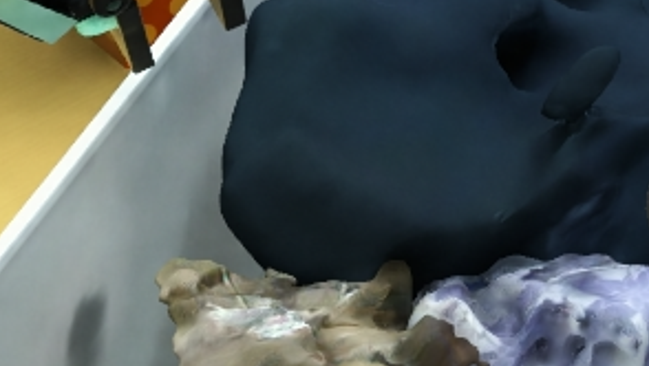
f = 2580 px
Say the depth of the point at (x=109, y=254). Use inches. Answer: 38.5 inches
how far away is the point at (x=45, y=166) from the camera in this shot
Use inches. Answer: 48.3 inches
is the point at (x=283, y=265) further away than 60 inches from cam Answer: no
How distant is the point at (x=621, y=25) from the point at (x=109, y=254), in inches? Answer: 8.6 inches
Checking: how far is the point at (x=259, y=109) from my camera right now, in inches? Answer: 37.7 inches
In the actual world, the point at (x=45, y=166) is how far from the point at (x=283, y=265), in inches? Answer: 11.9 inches
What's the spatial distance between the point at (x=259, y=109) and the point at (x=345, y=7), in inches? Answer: 2.0 inches
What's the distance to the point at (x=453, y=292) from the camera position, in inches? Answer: 37.1 inches
